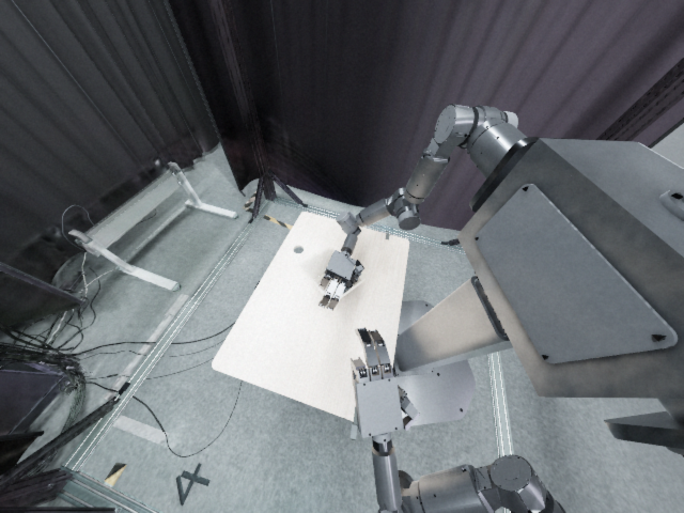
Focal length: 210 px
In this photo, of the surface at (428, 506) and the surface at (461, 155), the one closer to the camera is the surface at (428, 506).
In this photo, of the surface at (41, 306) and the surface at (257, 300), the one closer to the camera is the surface at (257, 300).
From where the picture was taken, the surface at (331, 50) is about 1283 millimeters away.
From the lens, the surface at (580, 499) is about 1021 millimeters away.
